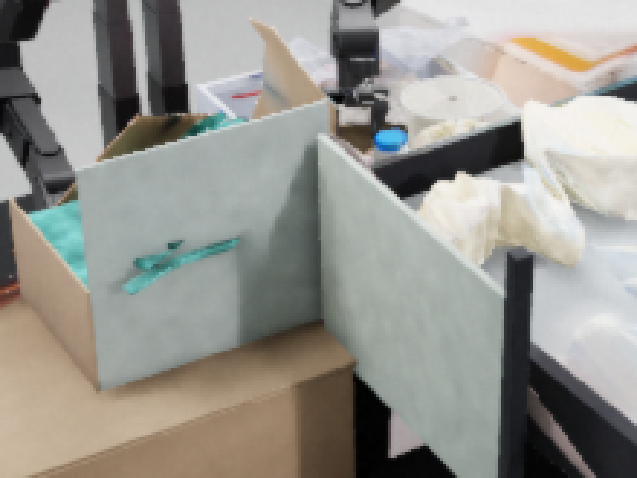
Question: Give me the direct distance from the spot at pixel (383, 354) to the cardboard box at (152, 154). Answer in centimeters.
Answer: ~43 cm

Question: Work out how far the spot at pixel (380, 149) is from the spot at pixel (447, 13). Answer in centimeters.
Answer: ~155 cm

Question: Looking at this photo, what's the depth of the cardboard box at (152, 154)? Answer in centimeters.
Answer: ~255 cm

Question: In this picture, how far from the camera is the spot at pixel (18, 380)? Answer in centimeters.
Answer: ~273 cm

Question: the spot at pixel (545, 160) vs the spot at pixel (571, 44), which is further away
Answer: the spot at pixel (571, 44)

